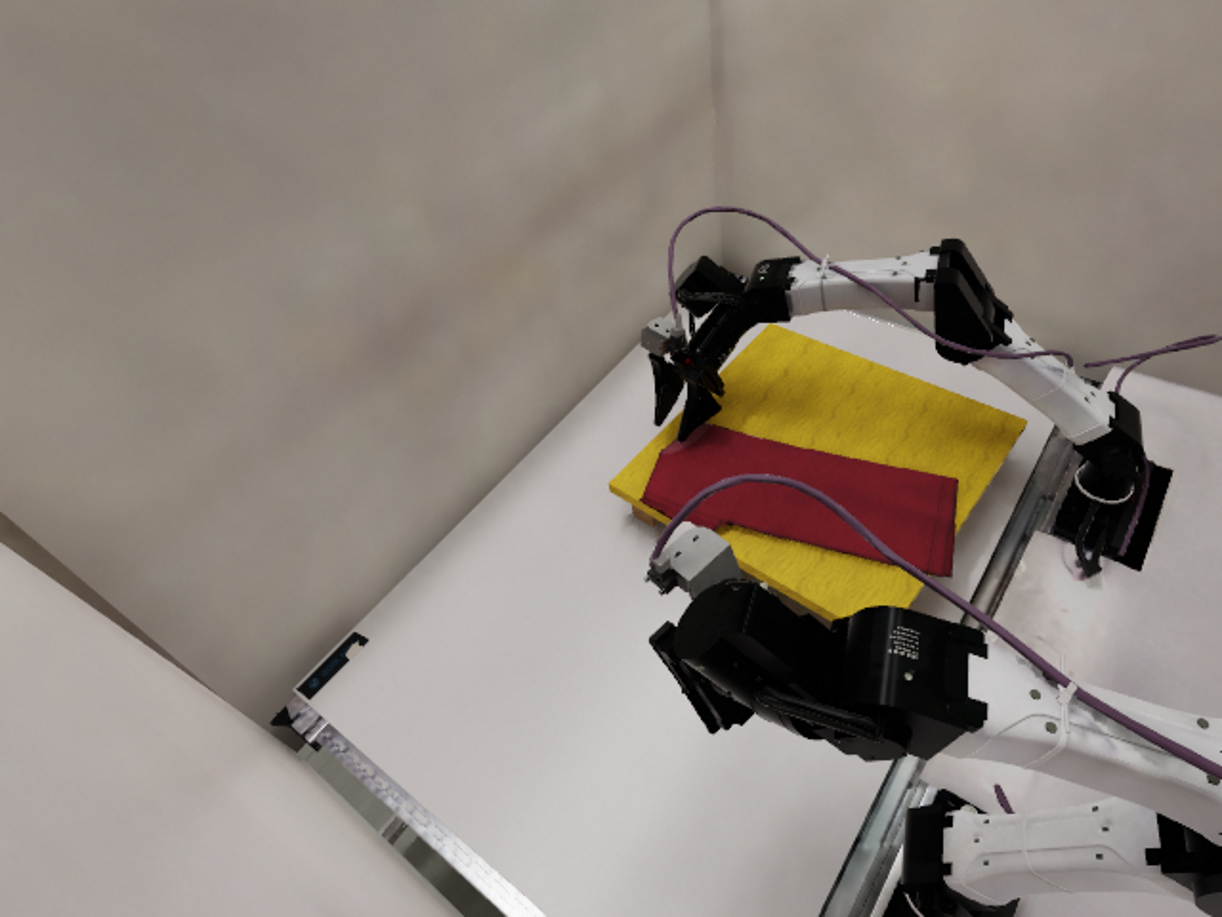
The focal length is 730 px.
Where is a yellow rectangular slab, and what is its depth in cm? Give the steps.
Location: (789, 392)
Opposite edges: (733, 360), (992, 478)
Apparent span = sqrt((992 - 733)**2 + (478 - 360)**2) = 285 px
Real span ~ 42.6 cm
Distance from the camera = focal length * real span / apparent span = 730 * 42.6 / 285 = 109.1 cm
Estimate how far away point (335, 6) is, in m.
0.728
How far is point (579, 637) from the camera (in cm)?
100.9
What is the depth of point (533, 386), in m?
1.200
